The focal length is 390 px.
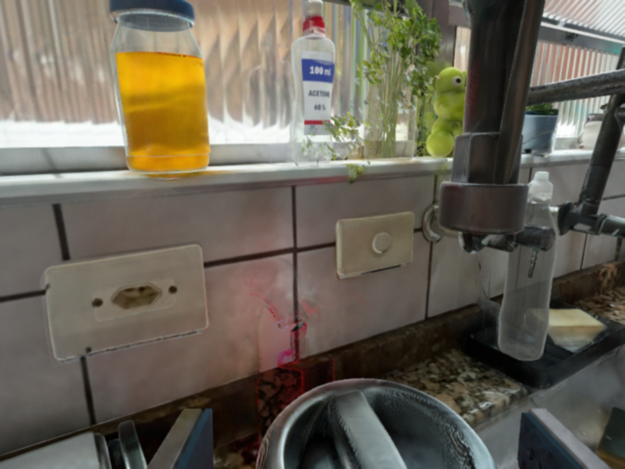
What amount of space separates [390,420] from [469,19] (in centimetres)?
21.6

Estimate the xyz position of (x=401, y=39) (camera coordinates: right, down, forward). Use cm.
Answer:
(9.2, -20.1, 40.5)

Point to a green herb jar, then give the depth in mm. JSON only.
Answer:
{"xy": [393, 118], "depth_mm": 444}

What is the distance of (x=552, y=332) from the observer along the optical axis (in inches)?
21.85

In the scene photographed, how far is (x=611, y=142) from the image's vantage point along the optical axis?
0.495 metres

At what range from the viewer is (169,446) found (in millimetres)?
103

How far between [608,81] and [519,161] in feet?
0.603

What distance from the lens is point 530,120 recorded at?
1.891 feet

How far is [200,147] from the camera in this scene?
33.6cm

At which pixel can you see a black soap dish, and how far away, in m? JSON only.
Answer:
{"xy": [557, 366], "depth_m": 0.480}

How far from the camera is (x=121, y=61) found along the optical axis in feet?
0.988

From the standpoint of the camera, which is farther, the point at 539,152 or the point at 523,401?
the point at 539,152

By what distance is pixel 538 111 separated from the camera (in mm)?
570

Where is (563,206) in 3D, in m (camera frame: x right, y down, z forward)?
(0.347, -0.039, 0.544)

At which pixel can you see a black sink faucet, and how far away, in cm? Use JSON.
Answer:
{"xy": [492, 194], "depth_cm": 21.5}

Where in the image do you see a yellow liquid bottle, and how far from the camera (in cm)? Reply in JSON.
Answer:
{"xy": [143, 63], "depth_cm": 29.8}

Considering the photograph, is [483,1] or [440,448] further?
[483,1]

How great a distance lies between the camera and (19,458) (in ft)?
0.896

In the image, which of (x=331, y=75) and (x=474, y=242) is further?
(x=474, y=242)

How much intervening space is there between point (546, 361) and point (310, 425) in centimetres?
52.5

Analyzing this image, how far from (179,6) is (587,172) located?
20.66 inches
